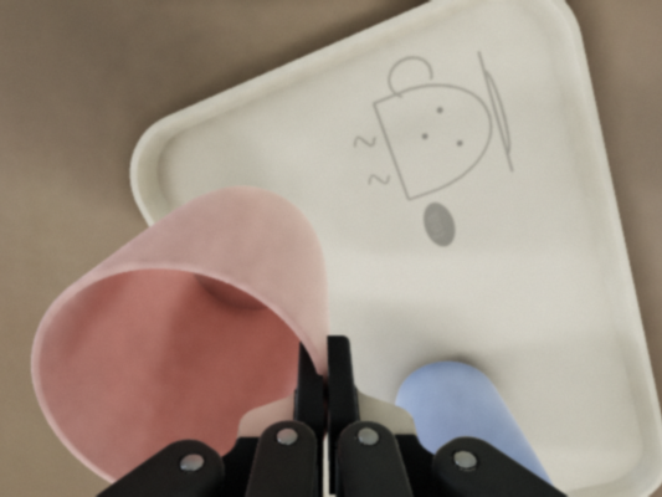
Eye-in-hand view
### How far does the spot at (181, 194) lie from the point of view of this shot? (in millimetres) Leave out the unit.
272

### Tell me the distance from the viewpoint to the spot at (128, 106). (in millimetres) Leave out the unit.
258

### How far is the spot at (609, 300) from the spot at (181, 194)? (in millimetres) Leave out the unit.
226

